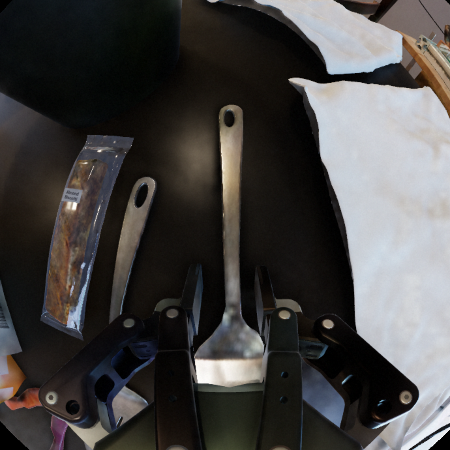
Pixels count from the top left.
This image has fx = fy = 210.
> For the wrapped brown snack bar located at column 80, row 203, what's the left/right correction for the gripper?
Left 4.0 inches
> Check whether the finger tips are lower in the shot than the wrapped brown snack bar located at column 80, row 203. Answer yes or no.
Yes
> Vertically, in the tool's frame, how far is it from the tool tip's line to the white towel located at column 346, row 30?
Up 10.3 inches
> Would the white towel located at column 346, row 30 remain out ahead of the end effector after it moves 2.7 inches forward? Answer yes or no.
Yes
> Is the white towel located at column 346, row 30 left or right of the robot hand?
Right
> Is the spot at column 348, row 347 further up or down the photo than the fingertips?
Down
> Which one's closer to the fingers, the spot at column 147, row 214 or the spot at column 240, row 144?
The spot at column 147, row 214
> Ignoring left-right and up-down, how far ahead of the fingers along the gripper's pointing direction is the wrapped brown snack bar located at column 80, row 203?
0.4 inches
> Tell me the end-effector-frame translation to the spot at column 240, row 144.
Right 0.4 inches, then up 3.0 inches, then forward 2.1 inches
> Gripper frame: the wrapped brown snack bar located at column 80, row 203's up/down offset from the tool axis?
Up 1.8 inches
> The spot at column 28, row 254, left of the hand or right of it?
Left
